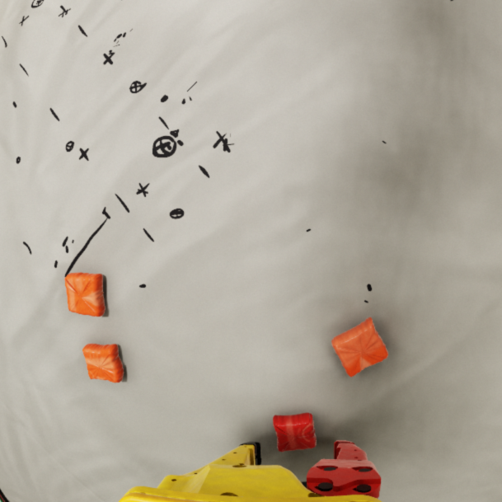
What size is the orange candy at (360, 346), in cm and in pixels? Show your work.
Actual span ≈ 2.1 cm
Edges: (339, 357), (379, 337)
Span in pixels = √((379 − 339)² + (357 − 337)²) = 45 px
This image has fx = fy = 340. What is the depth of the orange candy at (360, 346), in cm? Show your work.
Depth = focal length × actual span ÷ span in pixels = 340 × 2.1 ÷ 45 = 15.9 cm
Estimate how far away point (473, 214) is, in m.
0.139
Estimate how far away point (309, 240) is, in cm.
14.5
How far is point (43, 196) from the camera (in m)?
0.141
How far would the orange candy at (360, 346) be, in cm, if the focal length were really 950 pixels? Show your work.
Depth = focal length × actual span ÷ span in pixels = 950 × 2.1 ÷ 45 = 44.3 cm
